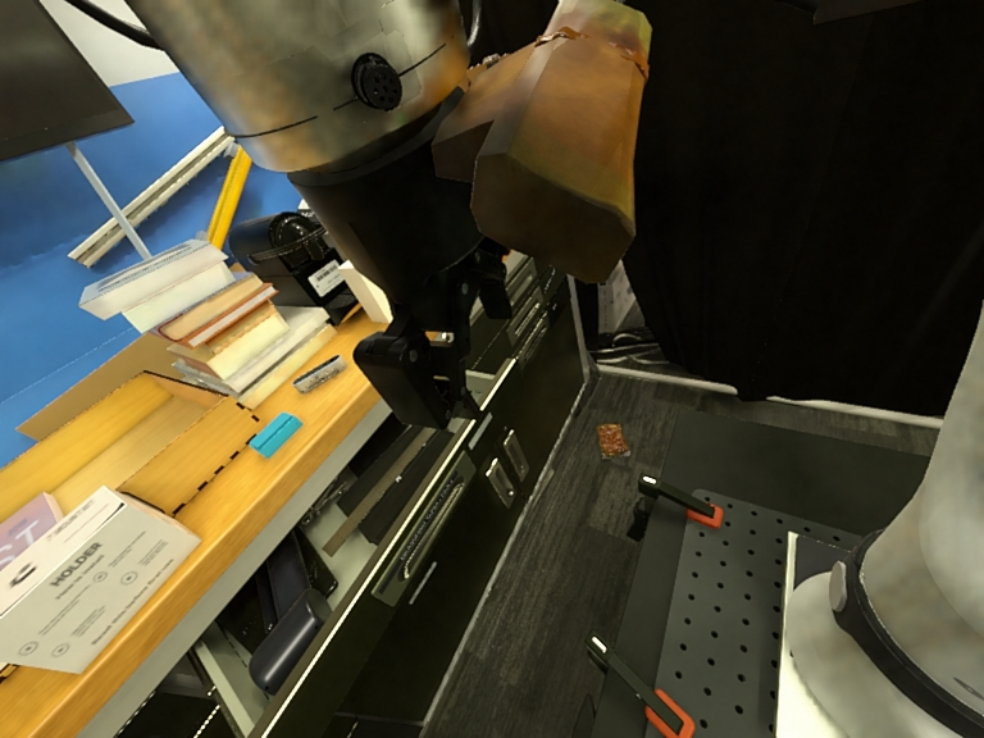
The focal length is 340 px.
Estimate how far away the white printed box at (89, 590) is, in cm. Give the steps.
Real size ~ 12.4 cm
Edges: (35, 541), (126, 623)
Apparent size = sqrt((126 - 35)**2 + (623 - 541)**2) = 122 px
Depth = focal length * real size / apparent size = 340 * 12.4 / 122 = 34.6 cm
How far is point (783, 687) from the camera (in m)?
0.30
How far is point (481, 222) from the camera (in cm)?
9.1
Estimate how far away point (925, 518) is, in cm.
17.9
